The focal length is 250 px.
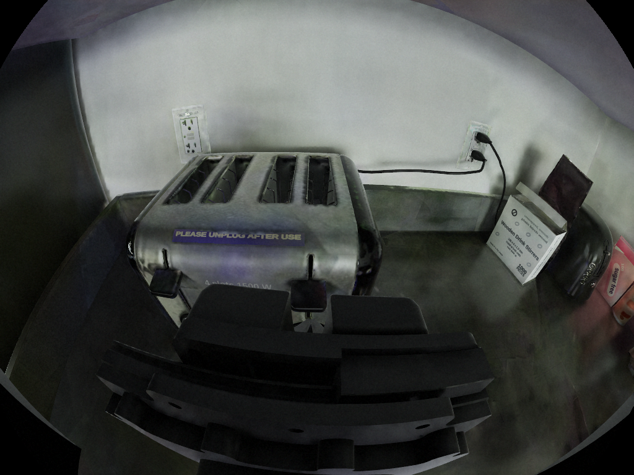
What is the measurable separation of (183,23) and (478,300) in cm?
70.2

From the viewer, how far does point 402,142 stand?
1.378 feet

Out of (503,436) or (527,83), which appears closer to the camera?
(503,436)

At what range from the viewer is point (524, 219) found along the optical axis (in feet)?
1.28

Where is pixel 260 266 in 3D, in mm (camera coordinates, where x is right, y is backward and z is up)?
(-50, -212, -26)

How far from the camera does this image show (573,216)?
12.45 inches

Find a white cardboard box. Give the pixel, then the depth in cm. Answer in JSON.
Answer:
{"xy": [526, 250], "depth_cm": 39.2}

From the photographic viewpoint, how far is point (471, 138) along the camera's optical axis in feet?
1.33

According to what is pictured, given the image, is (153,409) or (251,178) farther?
(251,178)

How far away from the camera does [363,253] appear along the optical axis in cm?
21.5

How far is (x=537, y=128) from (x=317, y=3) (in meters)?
0.55

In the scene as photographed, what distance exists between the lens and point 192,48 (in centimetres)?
28.1

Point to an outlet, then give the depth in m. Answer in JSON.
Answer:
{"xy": [464, 162], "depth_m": 0.440}

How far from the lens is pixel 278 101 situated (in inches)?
14.21

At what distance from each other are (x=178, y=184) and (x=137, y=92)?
245 mm

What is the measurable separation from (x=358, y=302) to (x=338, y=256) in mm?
164

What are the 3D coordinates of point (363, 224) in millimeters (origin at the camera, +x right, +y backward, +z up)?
(43, -226, 12)

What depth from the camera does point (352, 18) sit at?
274 millimetres

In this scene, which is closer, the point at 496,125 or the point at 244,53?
the point at 244,53
